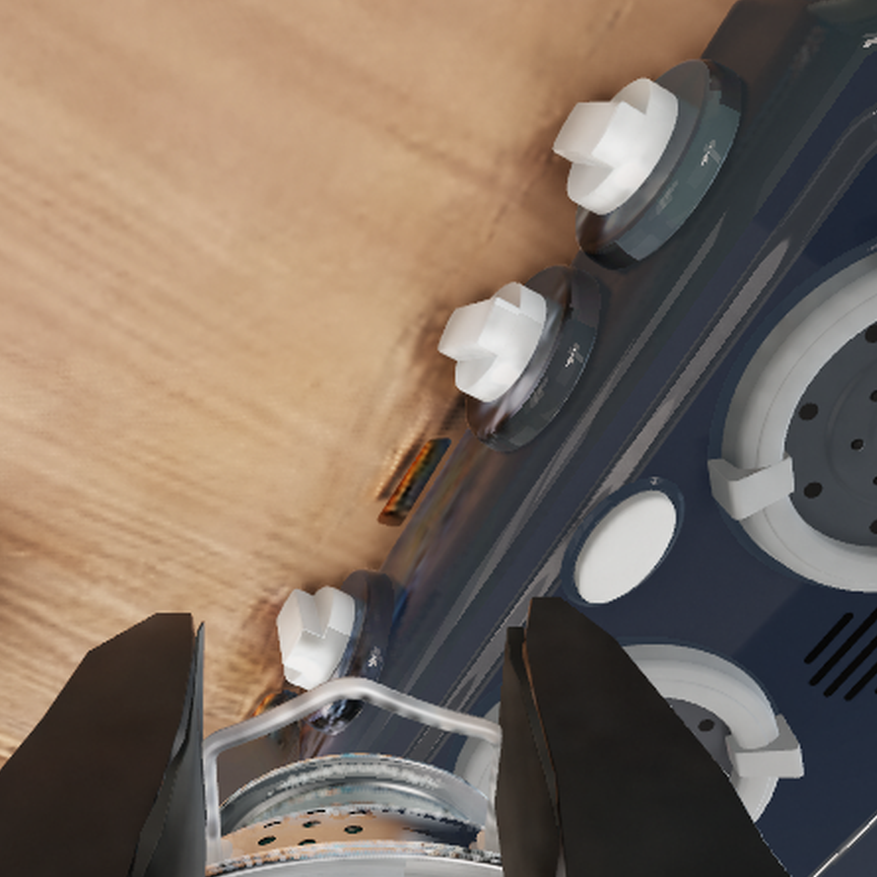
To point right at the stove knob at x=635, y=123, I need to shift 0.06 m to the right and 0.05 m up.
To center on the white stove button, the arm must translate right.
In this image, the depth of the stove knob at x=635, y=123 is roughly 0.18 m.
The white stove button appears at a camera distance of 0.20 m.
